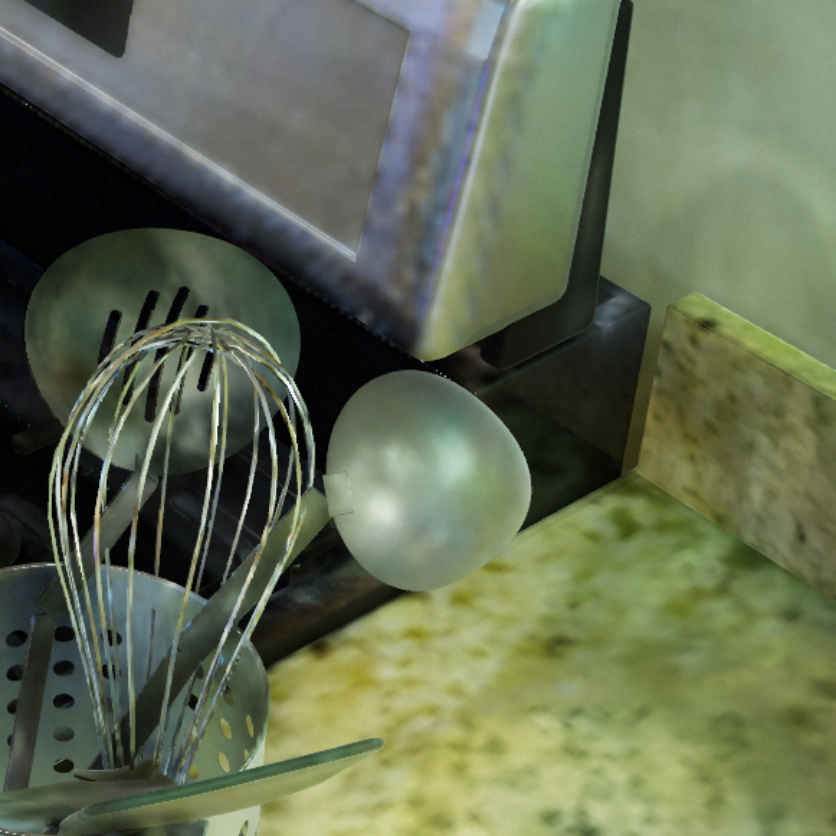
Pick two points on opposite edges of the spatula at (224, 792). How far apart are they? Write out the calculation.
Actual size ≈ 8.0 cm
Endpoints: (60, 831), (362, 760)
Apparent size = sqrt((362 - 60)^2 + (831 - 760)^2) = 310 px
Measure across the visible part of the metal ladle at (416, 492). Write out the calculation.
Actual size ≈ 7.1 cm
Endpoints: (392, 586), (447, 379)
Apparent size = sqrt((447 - 392)^2 + (586 - 379)^2) = 214 px
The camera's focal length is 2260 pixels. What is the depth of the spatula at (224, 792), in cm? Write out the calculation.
Depth = focal length * actual size / apparent size = 2260 * 8.0 / 310 = 58.3 cm
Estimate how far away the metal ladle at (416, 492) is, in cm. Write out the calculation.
Depth = focal length * actual size / apparent size = 2260 * 7.1 / 214 = 75.0 cm
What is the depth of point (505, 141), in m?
0.89
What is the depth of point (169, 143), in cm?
102.6
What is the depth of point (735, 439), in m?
1.03
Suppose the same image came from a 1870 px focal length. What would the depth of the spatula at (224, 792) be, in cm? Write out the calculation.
Depth = focal length * actual size / apparent size = 1870 * 8.0 / 310 = 48.3 cm
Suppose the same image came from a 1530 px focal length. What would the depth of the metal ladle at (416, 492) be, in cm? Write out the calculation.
Depth = focal length * actual size / apparent size = 1530 * 7.1 / 214 = 50.8 cm
